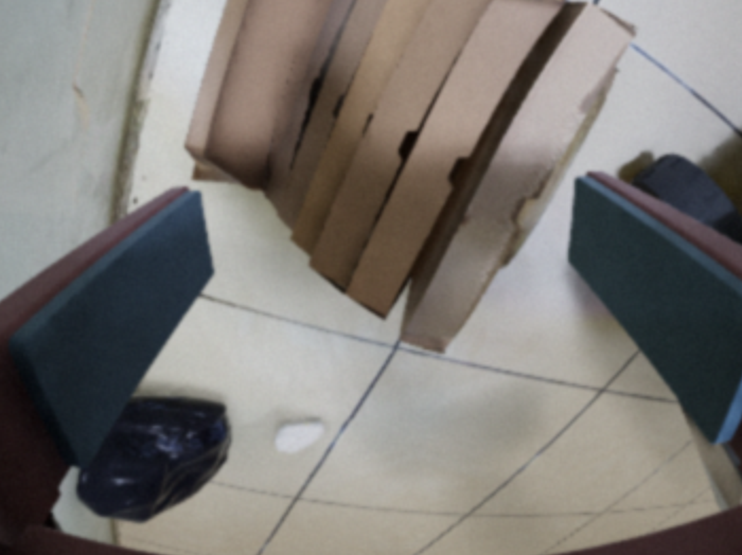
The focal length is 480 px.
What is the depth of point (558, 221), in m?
0.469
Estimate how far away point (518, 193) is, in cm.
19.3
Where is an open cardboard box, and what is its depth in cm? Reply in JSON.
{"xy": [403, 242], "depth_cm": 22.8}
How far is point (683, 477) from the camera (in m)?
0.937
